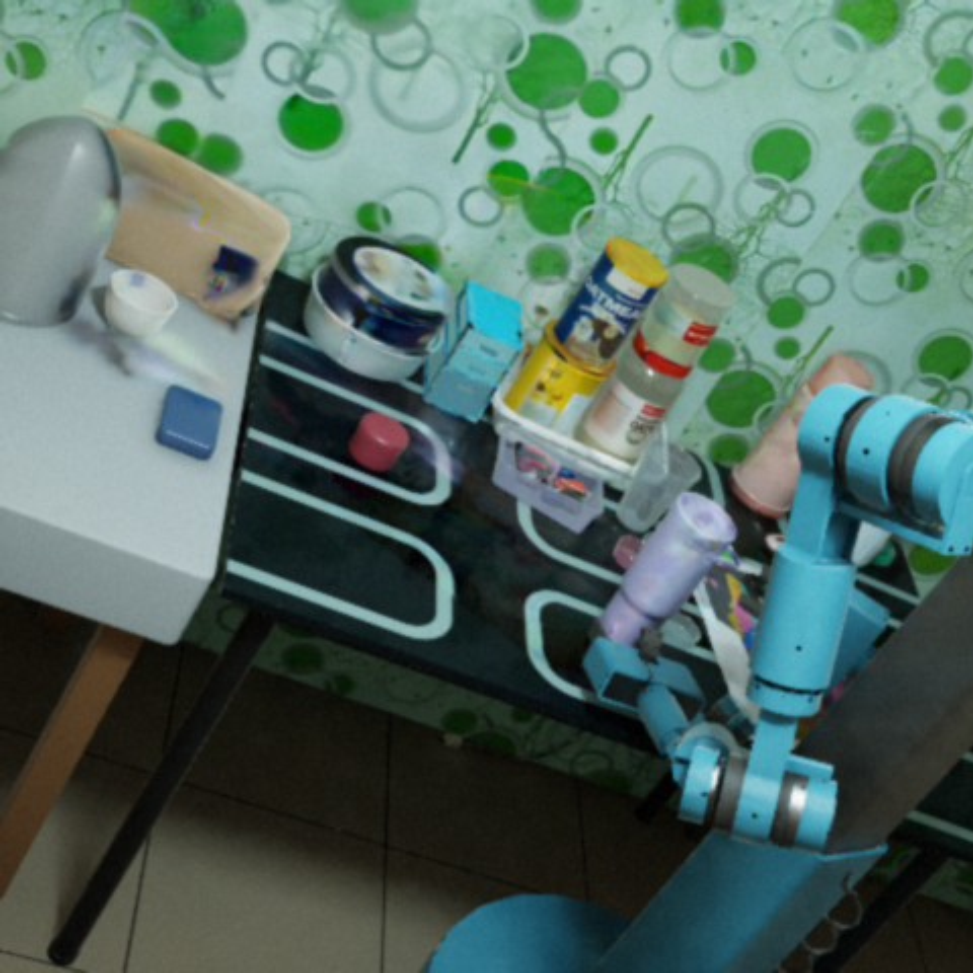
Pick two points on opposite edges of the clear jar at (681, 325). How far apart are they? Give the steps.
True size ≈ 10.0 cm
Edges: (651, 308), (709, 341)
Size in pixels = √((709 - 651)² + (341 - 308)²) = 67 px
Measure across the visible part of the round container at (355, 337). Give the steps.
True size ≈ 18.8 cm
Edges: (308, 299), (424, 360)
Size in pixels = √((424 - 308)² + (360 - 299)²) = 131 px
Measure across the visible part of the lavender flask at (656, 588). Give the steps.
True size ≈ 8.7 cm
Edges: (628, 568), (682, 607)
Size in pixels = √((682 - 628)² + (607 - 568)²) = 67 px
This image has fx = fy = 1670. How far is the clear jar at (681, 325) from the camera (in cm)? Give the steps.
Distance from the camera = focal length · true size / size in pixels = 1670 · 10.0 / 67 = 249.3 cm
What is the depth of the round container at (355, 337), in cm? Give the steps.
Distance from the camera = focal length · true size / size in pixels = 1670 · 18.8 / 131 = 239.7 cm
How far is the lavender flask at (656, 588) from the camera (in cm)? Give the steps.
Distance from the camera = focal length · true size / size in pixels = 1670 · 8.7 / 67 = 216.9 cm
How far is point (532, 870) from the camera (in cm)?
298.4
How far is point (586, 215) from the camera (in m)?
2.540
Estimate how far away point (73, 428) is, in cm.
202.8
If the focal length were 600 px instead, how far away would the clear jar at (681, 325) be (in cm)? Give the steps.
Distance from the camera = focal length · true size / size in pixels = 600 · 10.0 / 67 = 89.6 cm
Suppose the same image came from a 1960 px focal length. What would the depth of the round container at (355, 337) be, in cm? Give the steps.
Distance from the camera = focal length · true size / size in pixels = 1960 · 18.8 / 131 = 281.3 cm
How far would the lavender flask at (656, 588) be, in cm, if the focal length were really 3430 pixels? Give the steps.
Distance from the camera = focal length · true size / size in pixels = 3430 · 8.7 / 67 = 445.4 cm
